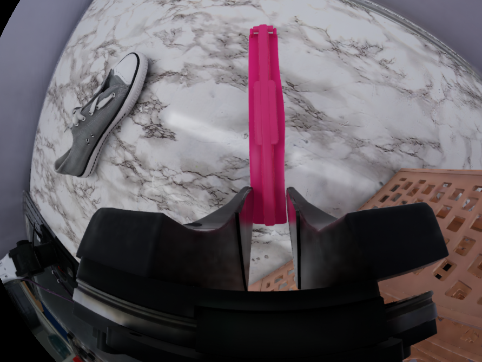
the pink bar breadth: 2.7 cm
Distance (the grey shoe at (94, 133), the pink bar at (261, 55)): 29.2 cm
farther of the grey shoe at (94, 133) and the pink bar: the grey shoe
